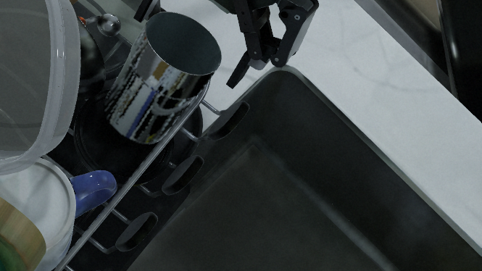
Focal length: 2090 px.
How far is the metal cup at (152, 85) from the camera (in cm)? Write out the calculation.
Physical size ~ 11.2 cm
Edge pixels: (118, 134), (199, 22)
Size in pixels = sqrt((199 - 118)**2 + (134 - 22)**2) = 138 px
Distance from the camera = focal length * physical size / size in pixels = 2090 * 11.2 / 138 = 169.6 cm
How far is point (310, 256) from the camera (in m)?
2.037
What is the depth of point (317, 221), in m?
2.048
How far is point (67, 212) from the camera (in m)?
1.635
